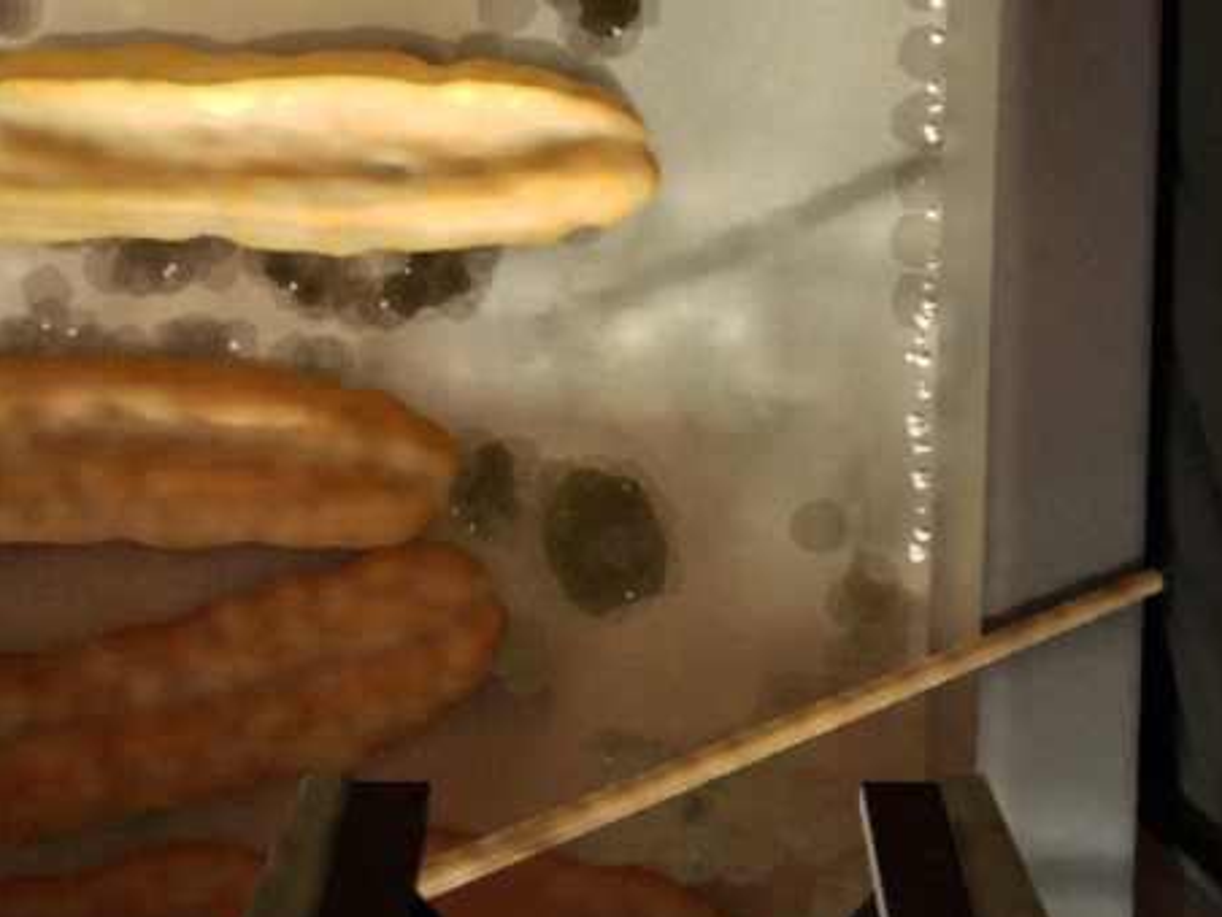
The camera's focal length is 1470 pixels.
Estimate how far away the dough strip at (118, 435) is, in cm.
53.5
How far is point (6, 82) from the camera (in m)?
0.53
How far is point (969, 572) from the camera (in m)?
0.40
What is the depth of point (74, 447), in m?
0.53
